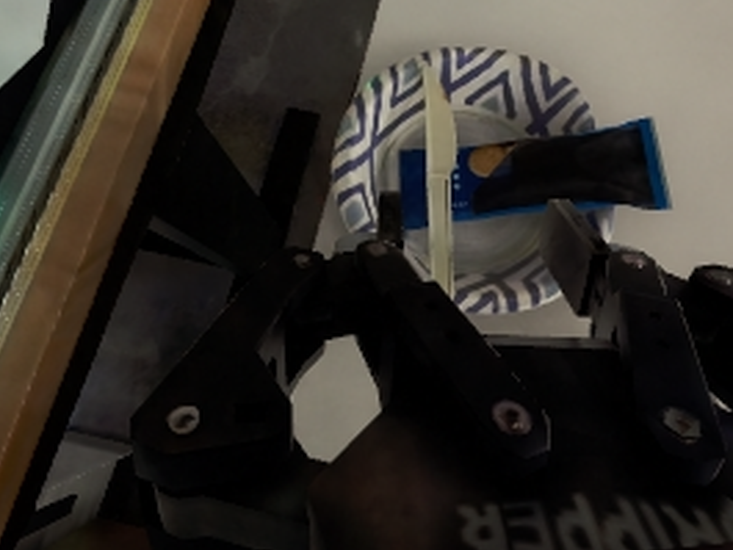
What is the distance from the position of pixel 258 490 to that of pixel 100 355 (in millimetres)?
1057

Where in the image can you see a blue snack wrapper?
[543, 175]

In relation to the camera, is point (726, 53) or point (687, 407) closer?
point (687, 407)

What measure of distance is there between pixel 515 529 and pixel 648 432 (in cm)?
2.5

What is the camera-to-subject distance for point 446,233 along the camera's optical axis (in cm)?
23.8

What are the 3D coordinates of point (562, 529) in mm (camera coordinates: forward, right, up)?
(70, 26, -31)

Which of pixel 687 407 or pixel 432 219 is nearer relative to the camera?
pixel 687 407

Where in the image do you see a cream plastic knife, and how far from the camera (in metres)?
[441, 167], 0.242 metres

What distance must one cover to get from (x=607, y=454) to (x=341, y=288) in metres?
0.06

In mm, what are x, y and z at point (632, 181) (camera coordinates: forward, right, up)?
(230, 132, 50)

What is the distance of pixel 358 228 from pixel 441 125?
0.234 ft

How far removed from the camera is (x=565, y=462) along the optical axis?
3.07 inches

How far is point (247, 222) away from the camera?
667 millimetres

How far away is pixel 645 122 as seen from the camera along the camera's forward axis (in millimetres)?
234

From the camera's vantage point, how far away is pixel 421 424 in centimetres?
8.5

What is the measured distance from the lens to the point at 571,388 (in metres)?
0.09

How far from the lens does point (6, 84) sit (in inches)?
9.96

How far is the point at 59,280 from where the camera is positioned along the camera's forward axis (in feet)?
0.96

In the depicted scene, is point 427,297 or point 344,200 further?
point 344,200
